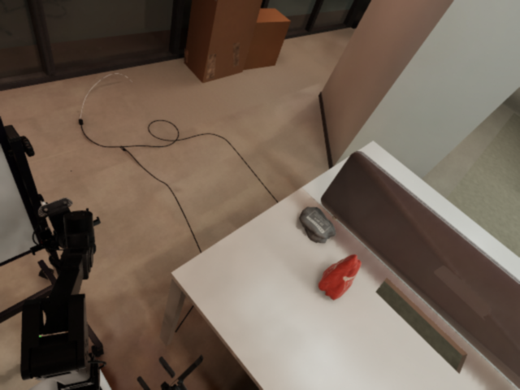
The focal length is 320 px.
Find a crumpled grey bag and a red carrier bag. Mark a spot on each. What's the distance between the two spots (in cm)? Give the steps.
Crumpled grey bag: pixel (325, 230), depth ≈ 128.1 cm
Red carrier bag: pixel (334, 286), depth ≈ 110.1 cm
Gap in the image plane ≈ 17.1 cm
Depth gap = 128.1 − 110.1 = 18.0 cm
Total distance = √(gap in the image plane² + depth gap²) = √(17.1² + 18.0²) = 24.8 cm
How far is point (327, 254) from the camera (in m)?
1.26
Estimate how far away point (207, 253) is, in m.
1.11
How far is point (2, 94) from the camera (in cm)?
224.3
